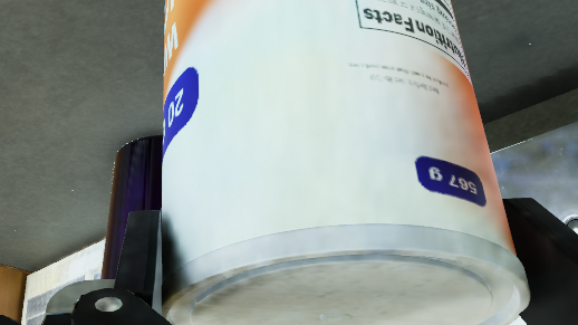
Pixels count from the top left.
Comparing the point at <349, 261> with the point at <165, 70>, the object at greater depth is the point at <165, 70>.
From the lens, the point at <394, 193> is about 13.3 centimeters away.
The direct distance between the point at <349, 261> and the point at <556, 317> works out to 4.4 centimeters.
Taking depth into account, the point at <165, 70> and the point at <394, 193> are 7.2 centimeters apart.
